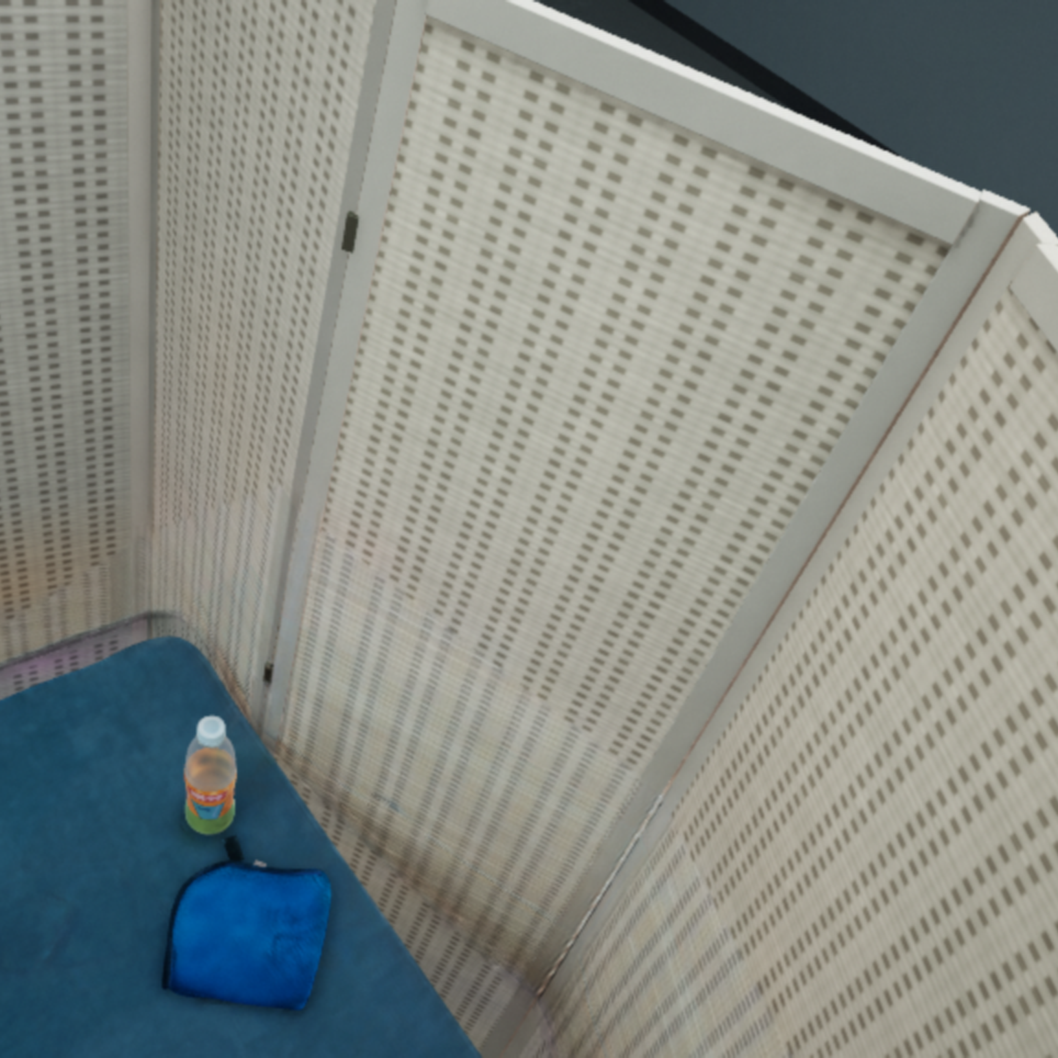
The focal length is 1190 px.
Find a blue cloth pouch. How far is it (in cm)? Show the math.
Pixel: (223, 930)
Edges: (172, 908), (324, 939)
Span in the image = √((324 - 172)² + (939 - 908)²) = 155 px
Real span ≈ 17.6 cm
Depth = focal length × real span / span in the image = 1190 × 17.6 / 155 = 135.1 cm
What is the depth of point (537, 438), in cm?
107.3
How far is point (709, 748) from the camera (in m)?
1.19
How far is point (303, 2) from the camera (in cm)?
100.2
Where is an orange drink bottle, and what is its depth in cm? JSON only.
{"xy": [213, 801], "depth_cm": 137.4}
